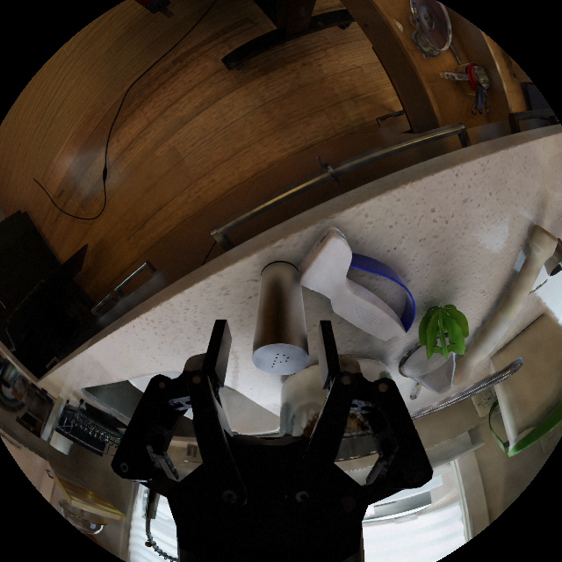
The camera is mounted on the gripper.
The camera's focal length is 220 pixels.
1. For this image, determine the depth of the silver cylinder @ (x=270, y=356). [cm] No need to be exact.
Depth: 11cm.
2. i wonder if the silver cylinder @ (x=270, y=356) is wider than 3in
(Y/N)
N.
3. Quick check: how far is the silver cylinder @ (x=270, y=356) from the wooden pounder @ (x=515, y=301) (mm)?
Roughly 305mm.
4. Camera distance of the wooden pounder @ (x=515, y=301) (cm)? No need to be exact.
I'd estimate 17cm.
